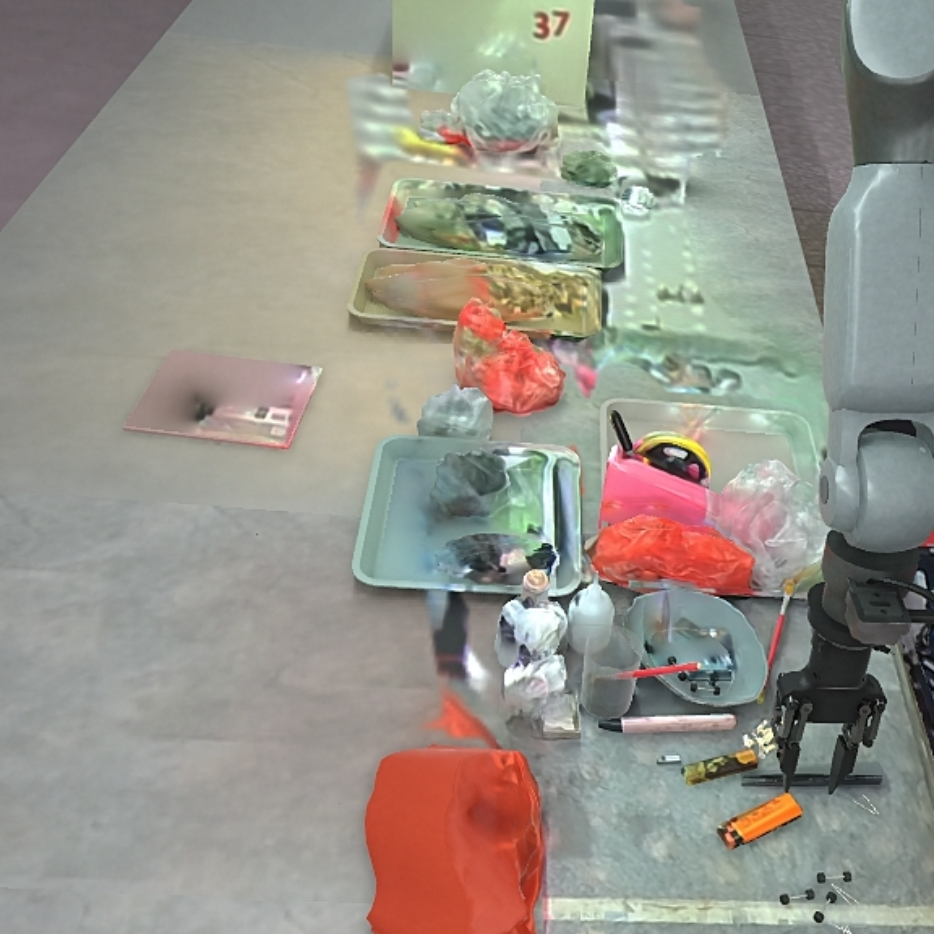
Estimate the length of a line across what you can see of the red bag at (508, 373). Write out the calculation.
Actual size ≈ 15.9 cm
Edge pixels: (455, 328), (549, 408)
Size in pixels = √((549 - 455)² + (408 - 328)²) = 123 px
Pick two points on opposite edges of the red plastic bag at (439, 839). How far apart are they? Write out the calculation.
Actual size ≈ 15.2 cm
Edge pixels: (366, 839), (544, 839)
Size in pixels = 544 - 366 = 178 px
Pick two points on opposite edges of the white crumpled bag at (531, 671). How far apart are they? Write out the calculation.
Actual size ≈ 12.0 cm
Edge pixels: (531, 596), (531, 718)
Size in pixels = 718 - 596 = 122 px
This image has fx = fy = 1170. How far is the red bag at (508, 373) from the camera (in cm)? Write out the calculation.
Distance from the camera = focal length · actual size / size in pixels = 1170 · 15.9 / 123 = 151.2 cm
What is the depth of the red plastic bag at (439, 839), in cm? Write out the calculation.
Distance from the camera = focal length · actual size / size in pixels = 1170 · 15.2 / 178 = 99.9 cm
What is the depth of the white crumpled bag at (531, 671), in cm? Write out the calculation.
Distance from the camera = focal length · actual size / size in pixels = 1170 · 12.0 / 122 = 115.1 cm
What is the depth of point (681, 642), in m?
1.235
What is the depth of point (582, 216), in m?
1.962
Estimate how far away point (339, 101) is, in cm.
221.7
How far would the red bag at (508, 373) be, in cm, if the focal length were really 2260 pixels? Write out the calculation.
Distance from the camera = focal length · actual size / size in pixels = 2260 · 15.9 / 123 = 292.1 cm
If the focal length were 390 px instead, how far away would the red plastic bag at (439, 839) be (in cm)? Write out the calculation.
Distance from the camera = focal length · actual size / size in pixels = 390 · 15.2 / 178 = 33.3 cm
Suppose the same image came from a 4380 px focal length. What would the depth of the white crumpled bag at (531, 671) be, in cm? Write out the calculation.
Distance from the camera = focal length · actual size / size in pixels = 4380 · 12.0 / 122 = 430.8 cm
